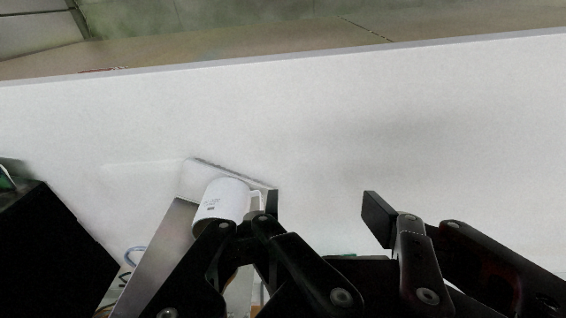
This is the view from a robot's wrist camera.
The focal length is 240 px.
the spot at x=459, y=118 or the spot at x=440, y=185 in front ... The spot at x=459, y=118
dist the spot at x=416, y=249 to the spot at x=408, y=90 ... 0.33 metres
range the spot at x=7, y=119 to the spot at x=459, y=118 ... 0.73 metres
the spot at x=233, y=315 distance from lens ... 0.35 metres
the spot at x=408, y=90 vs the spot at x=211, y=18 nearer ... The spot at x=408, y=90
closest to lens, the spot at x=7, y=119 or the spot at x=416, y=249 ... The spot at x=416, y=249
